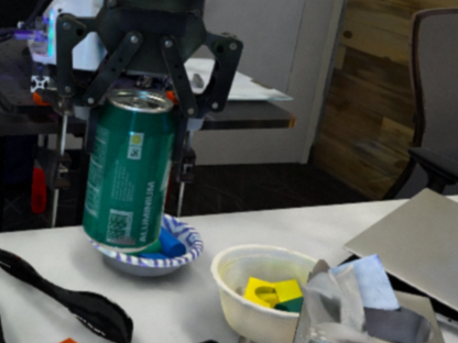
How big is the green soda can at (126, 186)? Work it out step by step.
True size ~ 13.1 cm
Endpoints: (116, 251), (141, 91)
Size in pixels = sqrt((141 - 116)**2 + (251 - 91)**2) = 162 px
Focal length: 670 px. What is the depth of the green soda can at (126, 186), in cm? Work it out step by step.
Depth = focal length * true size / size in pixels = 670 * 13.1 / 162 = 54.2 cm
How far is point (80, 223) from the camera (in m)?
1.092
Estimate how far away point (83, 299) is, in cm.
73.1
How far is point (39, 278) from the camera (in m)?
0.784
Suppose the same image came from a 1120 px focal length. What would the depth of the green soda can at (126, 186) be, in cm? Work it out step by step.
Depth = focal length * true size / size in pixels = 1120 * 13.1 / 162 = 90.6 cm
